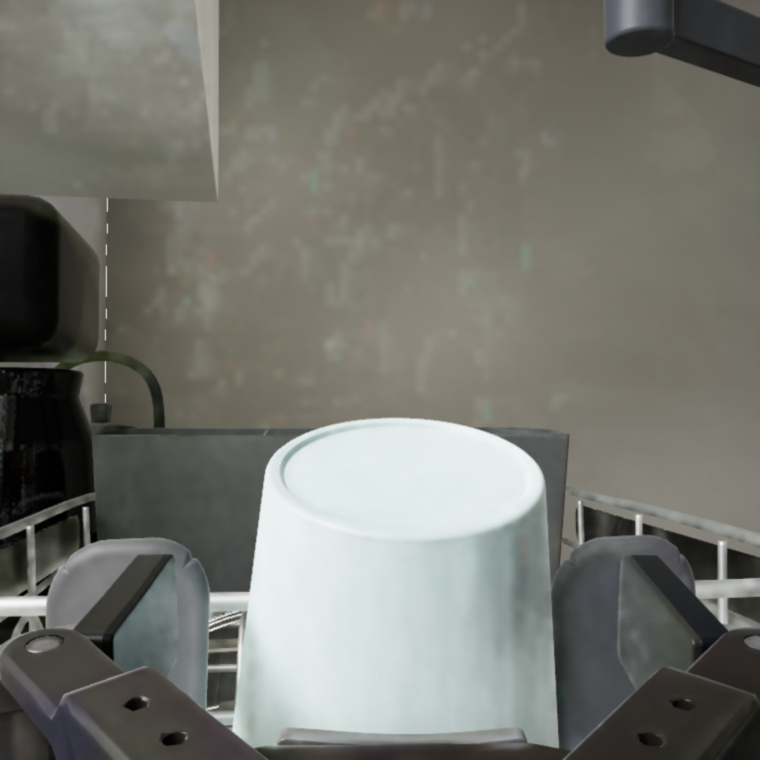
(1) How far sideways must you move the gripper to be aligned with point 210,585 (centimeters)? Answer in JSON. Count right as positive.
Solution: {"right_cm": -11.2}
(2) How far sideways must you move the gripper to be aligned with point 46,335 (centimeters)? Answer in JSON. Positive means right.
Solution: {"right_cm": -22.7}
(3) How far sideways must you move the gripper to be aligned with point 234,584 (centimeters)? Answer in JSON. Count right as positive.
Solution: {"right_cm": -9.7}
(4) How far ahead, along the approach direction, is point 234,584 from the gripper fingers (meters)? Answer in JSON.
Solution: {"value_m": 0.340}
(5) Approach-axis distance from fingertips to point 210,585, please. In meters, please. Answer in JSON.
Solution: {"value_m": 0.339}
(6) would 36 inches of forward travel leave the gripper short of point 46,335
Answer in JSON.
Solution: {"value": false}
